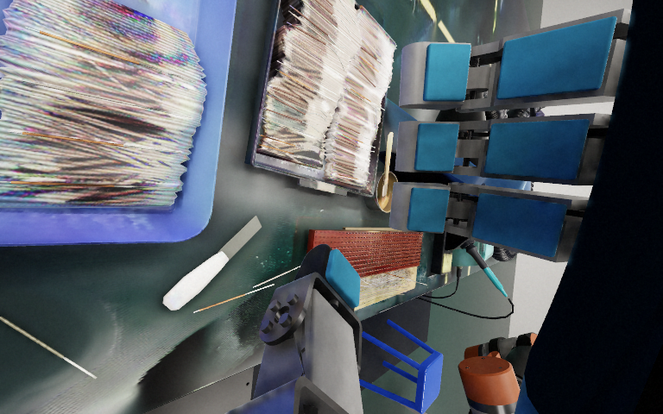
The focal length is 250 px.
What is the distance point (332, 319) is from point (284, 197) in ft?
0.757

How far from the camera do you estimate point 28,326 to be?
0.550 ft

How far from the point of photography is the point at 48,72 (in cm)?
15.2

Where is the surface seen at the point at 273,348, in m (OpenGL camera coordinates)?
(-0.018, -0.044, -0.078)

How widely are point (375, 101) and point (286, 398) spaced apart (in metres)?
0.390

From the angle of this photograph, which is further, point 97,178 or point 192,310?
point 192,310

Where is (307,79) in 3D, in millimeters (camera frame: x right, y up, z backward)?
(-27, 145, -286)

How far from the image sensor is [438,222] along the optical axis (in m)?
0.127

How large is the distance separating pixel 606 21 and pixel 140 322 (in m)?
0.325

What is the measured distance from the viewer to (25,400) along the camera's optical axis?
6.67 inches

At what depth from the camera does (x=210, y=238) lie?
0.248 meters

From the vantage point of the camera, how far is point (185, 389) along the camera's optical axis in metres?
0.242

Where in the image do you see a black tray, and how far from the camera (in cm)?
(297,170), 31.5 cm

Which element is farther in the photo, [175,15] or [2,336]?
[175,15]

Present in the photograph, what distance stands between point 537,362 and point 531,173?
11.6 centimetres

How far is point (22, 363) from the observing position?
16.7 cm

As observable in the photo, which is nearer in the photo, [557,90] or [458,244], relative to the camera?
[557,90]

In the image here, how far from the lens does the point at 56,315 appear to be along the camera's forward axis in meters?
0.177
